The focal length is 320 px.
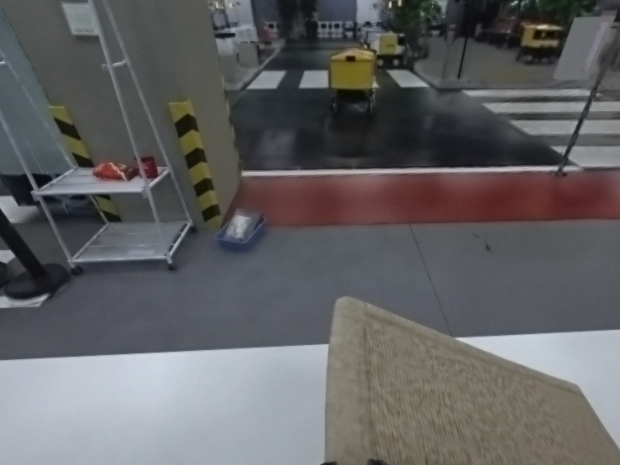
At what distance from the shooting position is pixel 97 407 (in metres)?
0.43

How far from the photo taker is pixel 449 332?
4.559ft

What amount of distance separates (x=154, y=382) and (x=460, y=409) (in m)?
0.44

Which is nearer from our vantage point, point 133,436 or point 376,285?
point 133,436

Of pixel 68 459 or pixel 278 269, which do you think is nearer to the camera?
pixel 68 459

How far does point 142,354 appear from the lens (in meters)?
0.50

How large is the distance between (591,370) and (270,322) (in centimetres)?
128.4

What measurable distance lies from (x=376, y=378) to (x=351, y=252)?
5.969ft

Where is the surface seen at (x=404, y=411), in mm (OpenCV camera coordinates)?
(40, 77, 128)

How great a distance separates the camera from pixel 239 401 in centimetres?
42.2

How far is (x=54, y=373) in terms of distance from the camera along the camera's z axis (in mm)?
486

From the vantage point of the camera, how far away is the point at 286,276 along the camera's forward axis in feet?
5.89

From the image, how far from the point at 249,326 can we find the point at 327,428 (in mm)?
1492

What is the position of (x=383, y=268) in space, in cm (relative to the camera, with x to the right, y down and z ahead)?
(43.0, 22.4, 179.4)

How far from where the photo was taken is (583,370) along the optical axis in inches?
16.03

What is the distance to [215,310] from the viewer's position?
5.337ft
